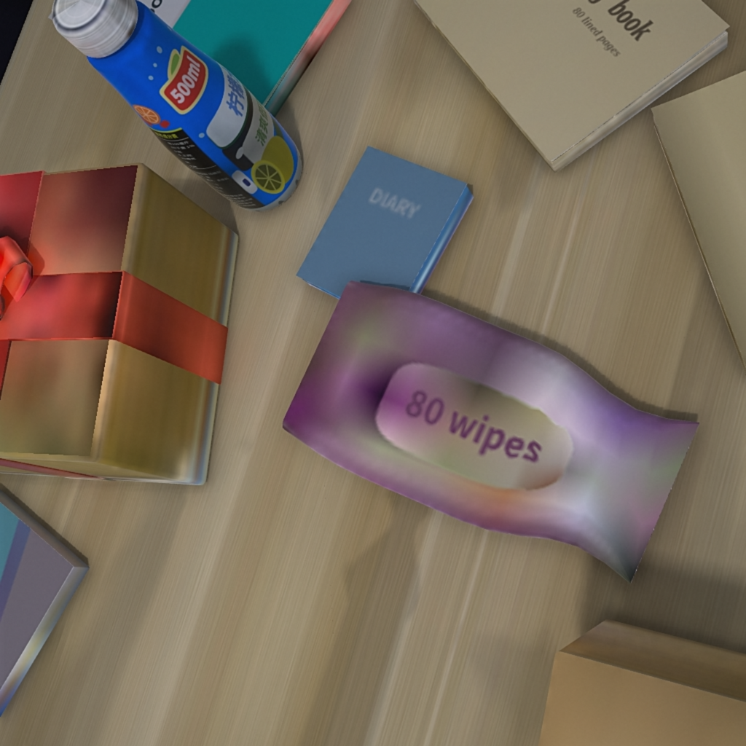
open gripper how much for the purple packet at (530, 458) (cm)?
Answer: approximately 11.1 centimeters
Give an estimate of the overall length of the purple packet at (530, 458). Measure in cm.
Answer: approximately 22.4 centimeters
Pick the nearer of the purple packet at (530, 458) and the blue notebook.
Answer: the purple packet
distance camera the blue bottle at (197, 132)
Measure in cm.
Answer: approximately 53.1 centimeters
